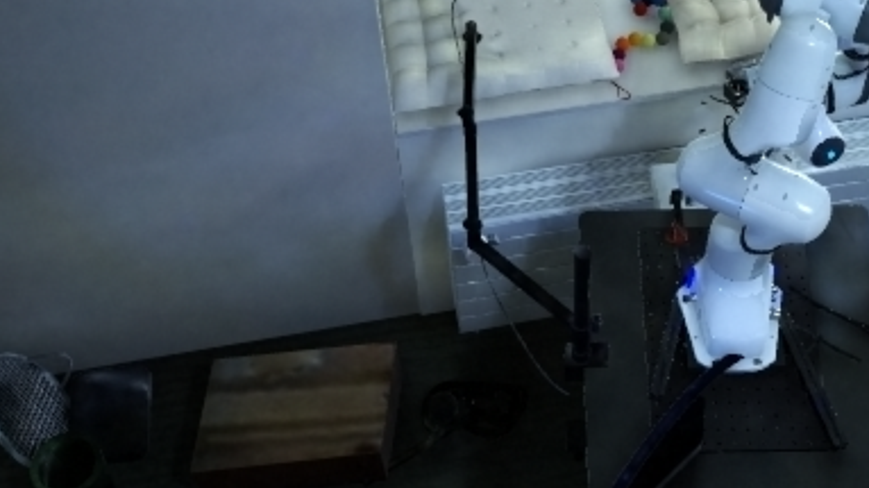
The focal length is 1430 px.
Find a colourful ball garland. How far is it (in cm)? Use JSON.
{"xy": [652, 5], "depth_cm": 294.1}
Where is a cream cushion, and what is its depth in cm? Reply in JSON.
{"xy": [532, 3], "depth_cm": 290.4}
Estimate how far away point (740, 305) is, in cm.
242.9
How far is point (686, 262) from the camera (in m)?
2.58
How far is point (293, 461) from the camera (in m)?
3.02
